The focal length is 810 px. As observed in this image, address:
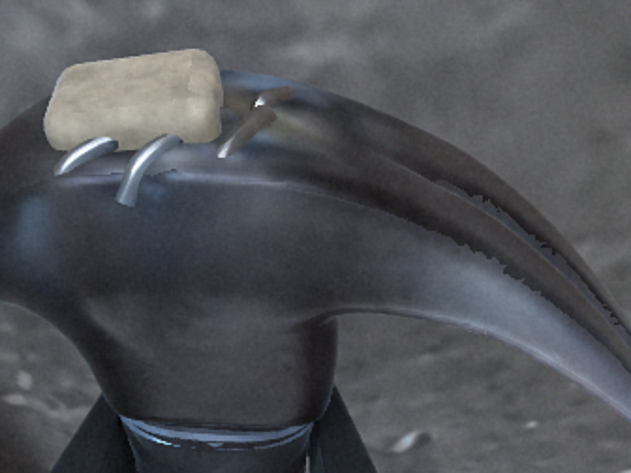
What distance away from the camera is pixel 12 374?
0.184m

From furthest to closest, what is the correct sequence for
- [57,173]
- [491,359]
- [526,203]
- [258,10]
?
[491,359]
[258,10]
[526,203]
[57,173]

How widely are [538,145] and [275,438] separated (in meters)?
0.072

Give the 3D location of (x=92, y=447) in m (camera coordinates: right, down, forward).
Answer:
(-0.029, 0.028, 0.102)

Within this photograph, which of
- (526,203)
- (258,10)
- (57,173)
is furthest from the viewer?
(258,10)

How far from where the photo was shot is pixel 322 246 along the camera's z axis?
0.078 m

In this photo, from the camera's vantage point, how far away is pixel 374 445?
20.9cm

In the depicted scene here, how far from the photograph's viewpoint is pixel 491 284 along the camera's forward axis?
0.270 feet

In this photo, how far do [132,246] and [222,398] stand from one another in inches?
0.97

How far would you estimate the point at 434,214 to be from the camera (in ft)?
0.264

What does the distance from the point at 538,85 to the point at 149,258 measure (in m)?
0.080

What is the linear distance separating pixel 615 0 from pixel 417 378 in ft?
0.314

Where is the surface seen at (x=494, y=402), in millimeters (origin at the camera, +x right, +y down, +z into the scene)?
(43, 40, 196)

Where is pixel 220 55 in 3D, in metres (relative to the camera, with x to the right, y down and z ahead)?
(-0.015, -0.028, 0.127)

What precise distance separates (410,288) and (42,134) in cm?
4.0

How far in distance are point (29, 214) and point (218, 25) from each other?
2.30 inches

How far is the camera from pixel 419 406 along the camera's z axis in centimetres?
19.7

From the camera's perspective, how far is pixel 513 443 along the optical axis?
0.210 m

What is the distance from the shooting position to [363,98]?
0.438 feet

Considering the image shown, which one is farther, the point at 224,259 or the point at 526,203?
the point at 526,203

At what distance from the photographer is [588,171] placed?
0.146m

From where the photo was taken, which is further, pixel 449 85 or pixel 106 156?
pixel 449 85

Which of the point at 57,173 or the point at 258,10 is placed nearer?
the point at 57,173
